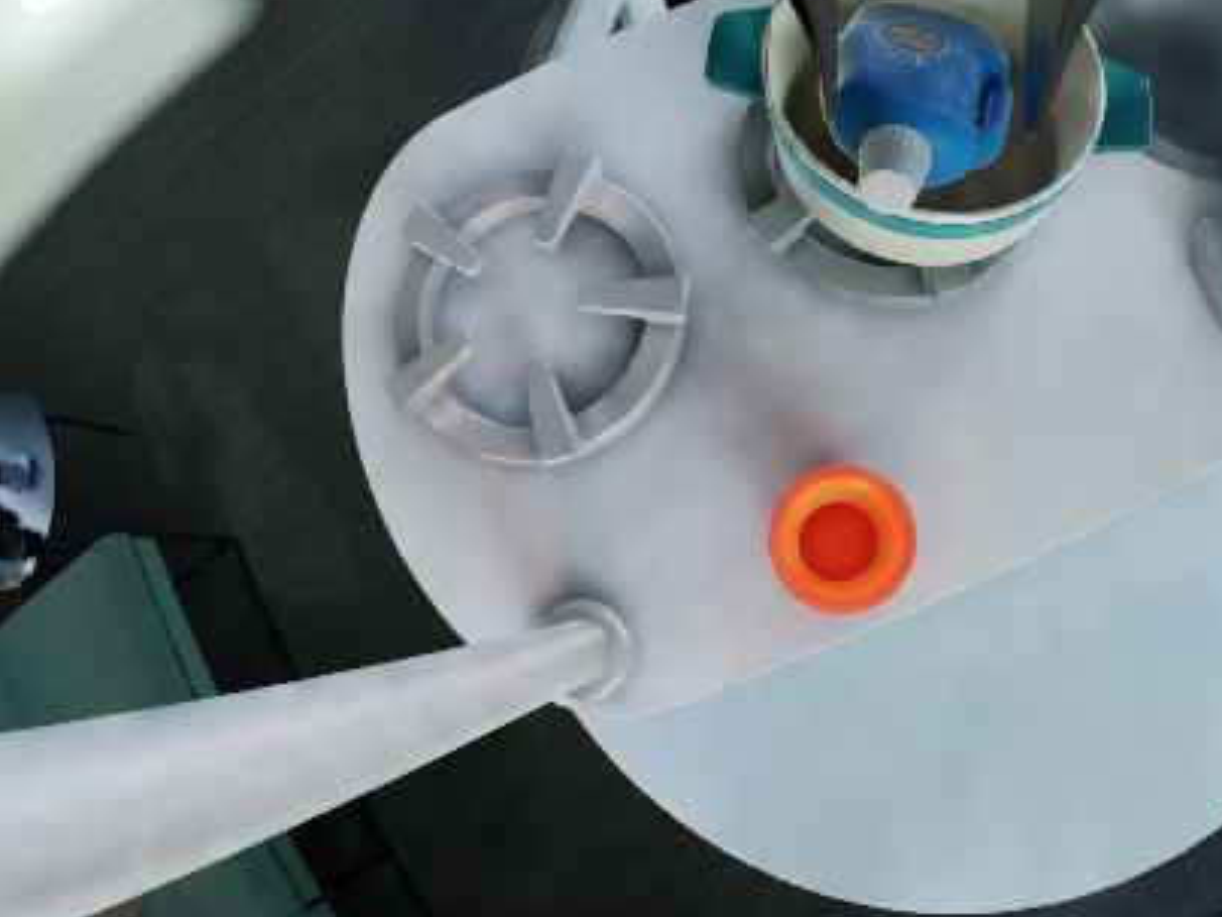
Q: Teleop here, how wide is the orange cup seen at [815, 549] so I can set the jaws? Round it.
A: 5 centimeters
